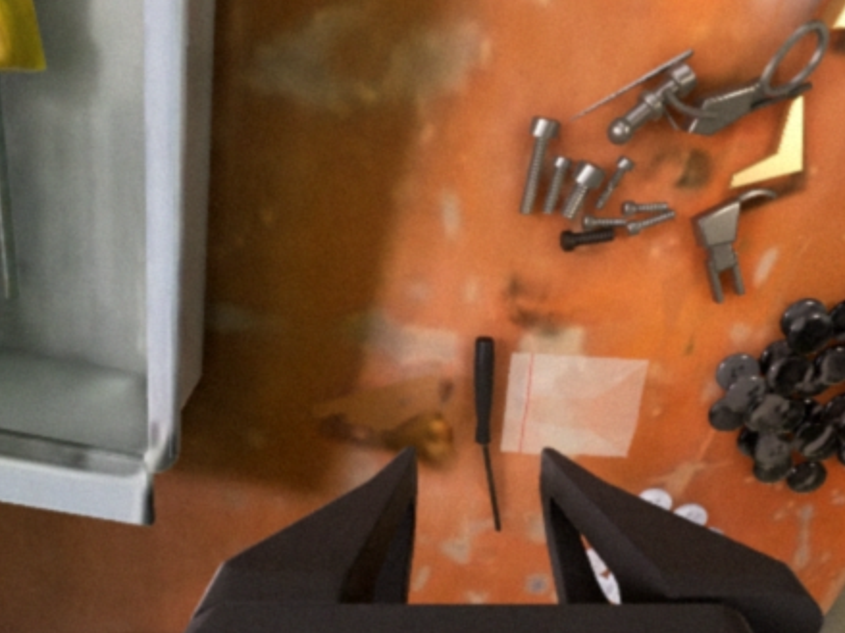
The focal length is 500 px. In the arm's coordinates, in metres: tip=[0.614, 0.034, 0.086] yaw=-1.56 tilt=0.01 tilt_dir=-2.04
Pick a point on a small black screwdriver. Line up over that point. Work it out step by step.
Small black screwdriver: pixel (484, 372)
Where the gripper would land: (472, 388)
Offset right in the picture ≈ 0.004 m
Offset up in the picture ≈ 0.011 m
Picture right, in the arm's axes = (cos(yaw), sin(yaw)) = (cos(-1.56), sin(-1.56)) = (0.011, -1.000)
Picture up, in the arm's axes = (-sin(yaw), cos(yaw)) = (1.000, 0.011)
Move = offset right × picture right + offset up × picture up = 0.004 × (0.011, -1.000) + 0.011 × (1.000, 0.011) = (0.011, -0.004) m
Target = tip + move = (0.614, 0.034) + (0.011, -0.004) = (0.625, 0.030) m
Distance to move = √(0.011² + (-0.004)²) = 0.012 m
Already lined up (within 0.02 m)? 0.012 < 0.02, so yes
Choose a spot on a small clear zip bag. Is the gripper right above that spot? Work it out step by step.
Small clear zip bag: pixel (557, 405)
Where the gripper would land: (472, 388)
Offset right in the picture ≈ 0.031 m
Offset up in the picture ≈ -0.002 m
Picture right, in the arm's axes = (cos(yaw), sin(yaw)) = (cos(-1.56), sin(-1.56)) = (0.011, -1.000)
Picture up, in the arm's axes = (-sin(yaw), cos(yaw)) = (1.000, 0.011)
Move = offset right × picture right + offset up × picture up = 0.031 × (0.011, -1.000) + (-0.002) × (1.000, 0.011) = (-0.002, -0.031) m
Target = tip + move = (0.614, 0.034) + (-0.002, -0.031) = (0.612, 0.003) m
Distance to move = √((-0.002)² + (-0.031)²) = 0.031 m
Lined up (within 0.02 m)? 0.031 ≥ 0.02, so no
